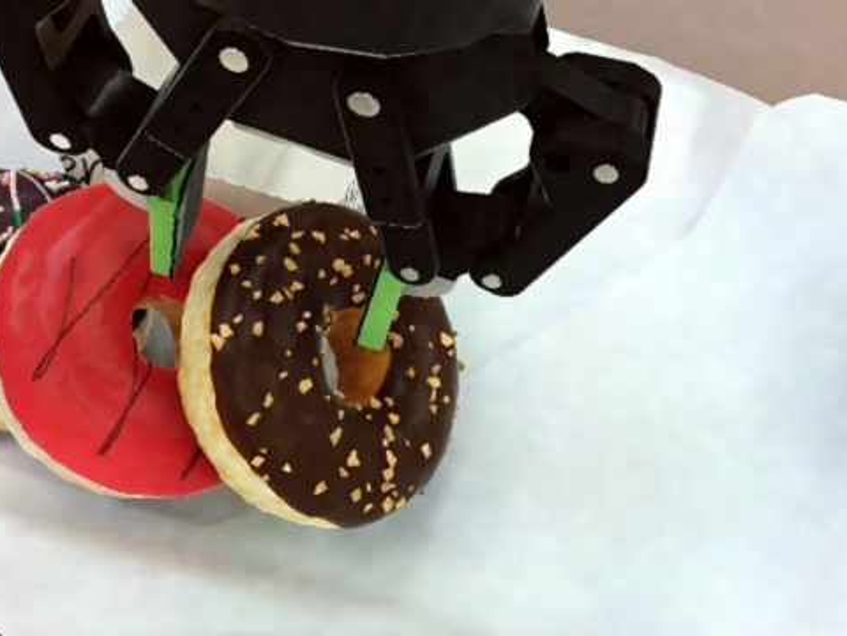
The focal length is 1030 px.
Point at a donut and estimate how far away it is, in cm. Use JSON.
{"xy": [292, 451], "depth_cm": 27.1}
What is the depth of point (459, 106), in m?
0.197
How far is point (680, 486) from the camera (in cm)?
34.5
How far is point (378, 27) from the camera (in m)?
0.155
